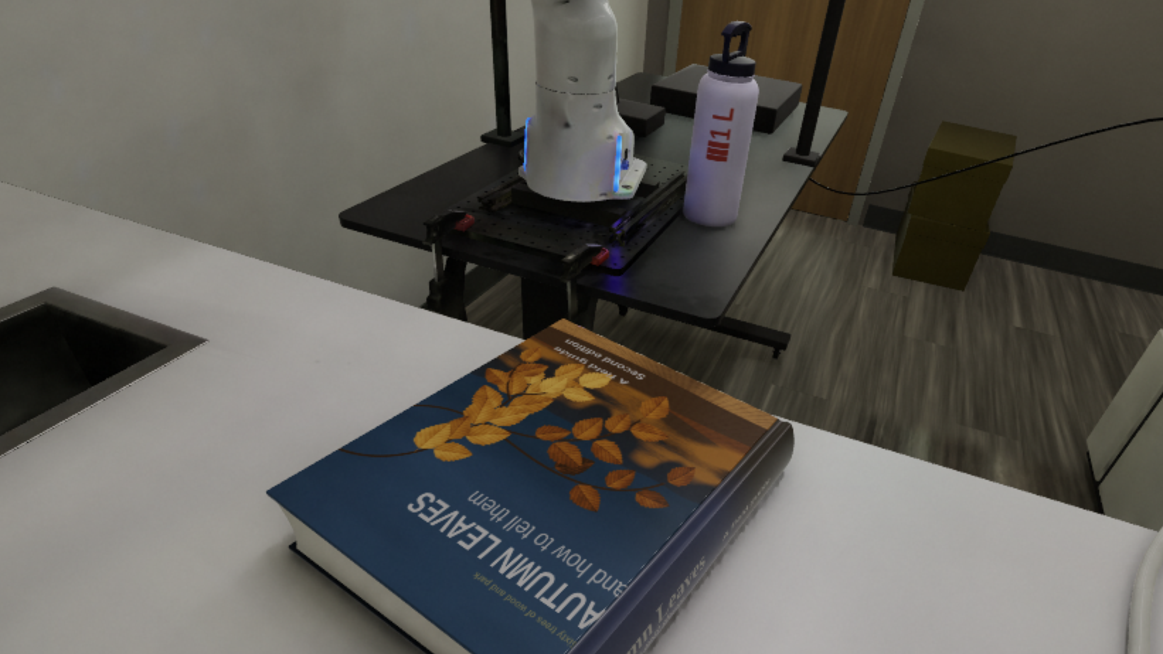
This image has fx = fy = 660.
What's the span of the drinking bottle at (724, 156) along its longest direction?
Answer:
213 millimeters.
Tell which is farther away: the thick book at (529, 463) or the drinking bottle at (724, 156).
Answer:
The drinking bottle lies farther out.
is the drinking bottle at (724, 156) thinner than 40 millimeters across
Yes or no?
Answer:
no
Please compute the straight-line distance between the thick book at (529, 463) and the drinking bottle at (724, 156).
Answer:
Close to 762 millimeters.
